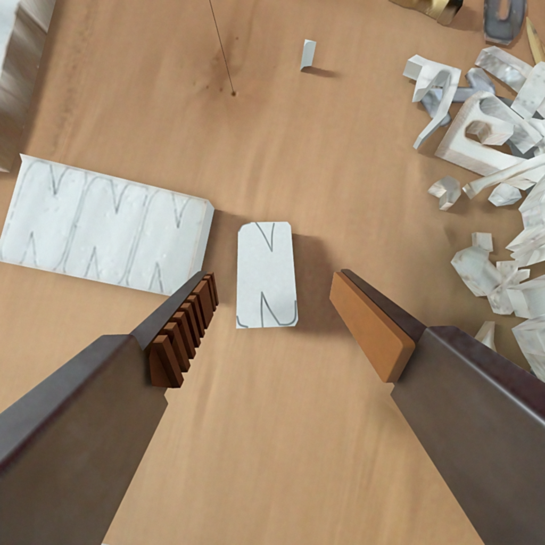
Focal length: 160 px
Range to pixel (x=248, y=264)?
3.6 inches or so.
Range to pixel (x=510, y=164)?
4.2 inches or so.
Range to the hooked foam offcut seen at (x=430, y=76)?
4.4 inches or so.
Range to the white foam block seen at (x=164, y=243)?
3.8 inches or so.
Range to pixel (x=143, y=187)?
3.9 inches or so.
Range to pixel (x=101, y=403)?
0.9 inches or so.
